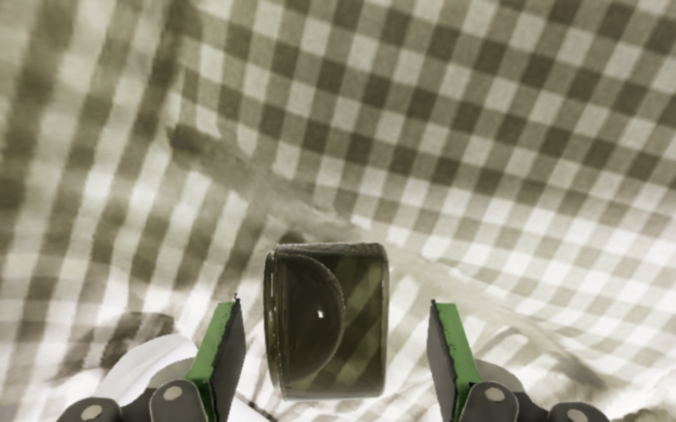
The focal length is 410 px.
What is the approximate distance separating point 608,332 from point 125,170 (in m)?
0.221

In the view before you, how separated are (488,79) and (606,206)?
7.0 centimetres

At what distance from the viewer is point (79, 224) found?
176 millimetres

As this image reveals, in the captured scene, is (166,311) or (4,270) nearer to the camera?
(4,270)

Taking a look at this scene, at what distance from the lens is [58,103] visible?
14.8 cm

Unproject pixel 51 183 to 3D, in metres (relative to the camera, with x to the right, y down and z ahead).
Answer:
(-0.112, -0.011, 0.162)

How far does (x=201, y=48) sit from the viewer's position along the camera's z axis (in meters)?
0.153

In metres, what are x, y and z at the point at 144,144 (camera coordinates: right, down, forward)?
(-0.079, -0.027, 0.169)

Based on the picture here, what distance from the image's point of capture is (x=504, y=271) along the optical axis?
176 millimetres

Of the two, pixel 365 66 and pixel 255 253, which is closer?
pixel 365 66

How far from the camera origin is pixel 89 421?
99 millimetres

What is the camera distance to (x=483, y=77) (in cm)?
14.7

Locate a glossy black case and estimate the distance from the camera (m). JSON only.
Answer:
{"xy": [329, 358], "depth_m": 0.166}

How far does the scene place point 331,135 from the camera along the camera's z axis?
15.9cm

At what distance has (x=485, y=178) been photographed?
16.1cm

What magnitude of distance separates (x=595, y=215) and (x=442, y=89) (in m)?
0.080

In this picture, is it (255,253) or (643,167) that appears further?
(255,253)

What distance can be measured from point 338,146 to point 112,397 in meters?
0.133
